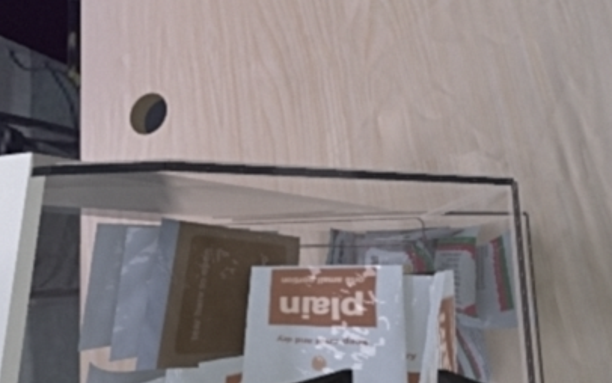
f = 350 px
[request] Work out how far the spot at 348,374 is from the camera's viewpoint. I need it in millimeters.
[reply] 94mm.
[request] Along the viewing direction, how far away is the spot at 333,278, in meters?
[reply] 0.145m.
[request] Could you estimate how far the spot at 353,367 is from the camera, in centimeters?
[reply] 13.3cm.
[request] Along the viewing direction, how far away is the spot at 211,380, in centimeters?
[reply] 18.4cm.
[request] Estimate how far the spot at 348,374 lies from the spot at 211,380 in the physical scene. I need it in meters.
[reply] 0.109m.
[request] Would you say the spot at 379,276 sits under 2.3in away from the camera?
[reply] No.
